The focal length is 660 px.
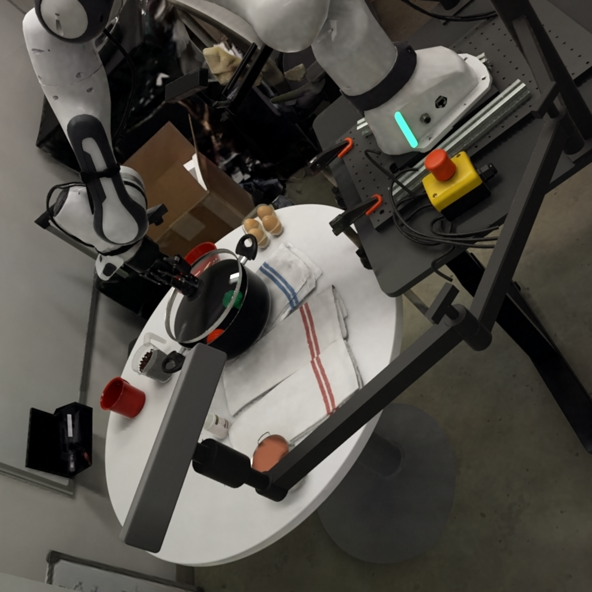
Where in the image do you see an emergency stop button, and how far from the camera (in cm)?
[439,165], 99.6 cm

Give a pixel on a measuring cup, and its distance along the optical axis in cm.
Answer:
[153,373], 165.6 cm

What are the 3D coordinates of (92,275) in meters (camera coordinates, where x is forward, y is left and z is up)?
(2.640, 0.818, 0.081)

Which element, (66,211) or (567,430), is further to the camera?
(567,430)

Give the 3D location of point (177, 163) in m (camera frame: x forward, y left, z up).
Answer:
(1.939, 0.350, 0.391)

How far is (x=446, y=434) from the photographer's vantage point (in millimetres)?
1909

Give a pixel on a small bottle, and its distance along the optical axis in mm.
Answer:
(222, 424), 1431 mm

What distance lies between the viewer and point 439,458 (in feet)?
6.182

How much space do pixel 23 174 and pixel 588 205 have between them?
6.822 feet

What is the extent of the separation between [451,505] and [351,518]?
1.075 feet

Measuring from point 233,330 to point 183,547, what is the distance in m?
0.465

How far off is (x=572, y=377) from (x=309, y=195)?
1.573 meters

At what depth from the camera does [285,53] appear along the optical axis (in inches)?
106.27

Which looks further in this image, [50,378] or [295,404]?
[50,378]

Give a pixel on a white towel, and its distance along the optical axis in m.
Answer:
[319,329], 1.414 m

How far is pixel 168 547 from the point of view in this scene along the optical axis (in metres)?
1.390

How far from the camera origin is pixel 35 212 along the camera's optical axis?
2561 millimetres

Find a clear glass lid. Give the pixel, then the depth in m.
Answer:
[217, 266], 1.500 m

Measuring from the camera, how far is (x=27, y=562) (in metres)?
1.815

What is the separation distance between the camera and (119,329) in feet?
8.606

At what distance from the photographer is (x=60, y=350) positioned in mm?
2297

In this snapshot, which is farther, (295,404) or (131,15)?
(131,15)
